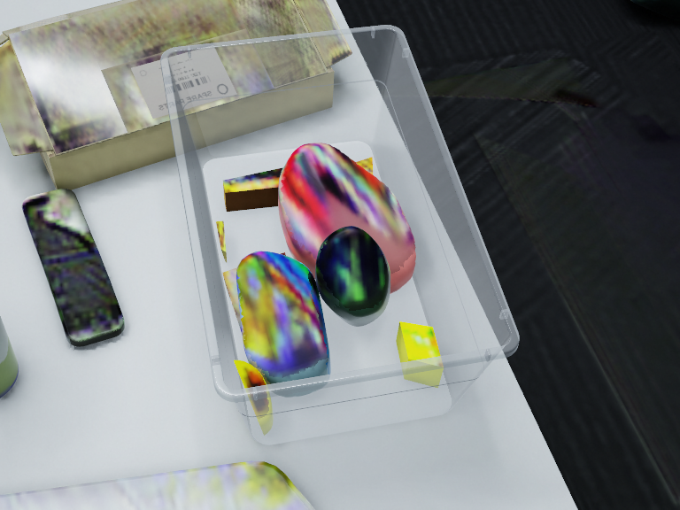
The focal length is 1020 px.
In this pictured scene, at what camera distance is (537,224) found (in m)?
1.841

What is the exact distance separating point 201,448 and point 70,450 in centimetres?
9.3

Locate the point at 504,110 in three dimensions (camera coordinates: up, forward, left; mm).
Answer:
(285, 2014, -323)

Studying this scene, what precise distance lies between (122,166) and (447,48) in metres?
1.347

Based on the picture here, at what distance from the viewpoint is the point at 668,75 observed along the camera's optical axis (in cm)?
209.9

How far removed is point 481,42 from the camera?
2132mm

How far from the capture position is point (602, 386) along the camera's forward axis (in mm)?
1642

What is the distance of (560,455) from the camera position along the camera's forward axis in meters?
1.564

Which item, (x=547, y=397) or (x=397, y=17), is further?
(x=397, y=17)

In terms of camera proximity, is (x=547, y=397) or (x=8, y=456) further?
(x=547, y=397)

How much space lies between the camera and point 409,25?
7.071ft

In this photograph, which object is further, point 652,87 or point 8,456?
point 652,87

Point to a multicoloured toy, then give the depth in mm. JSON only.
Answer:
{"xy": [280, 344], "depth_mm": 736}

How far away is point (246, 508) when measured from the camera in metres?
0.695

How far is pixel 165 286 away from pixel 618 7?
1686 millimetres

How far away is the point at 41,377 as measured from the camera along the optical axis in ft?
2.507

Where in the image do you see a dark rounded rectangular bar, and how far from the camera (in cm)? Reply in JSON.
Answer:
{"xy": [61, 212], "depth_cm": 84.8}

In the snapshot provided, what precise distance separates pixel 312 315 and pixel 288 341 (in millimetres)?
26

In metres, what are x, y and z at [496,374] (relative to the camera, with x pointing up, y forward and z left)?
(-0.092, 0.785, -0.120)
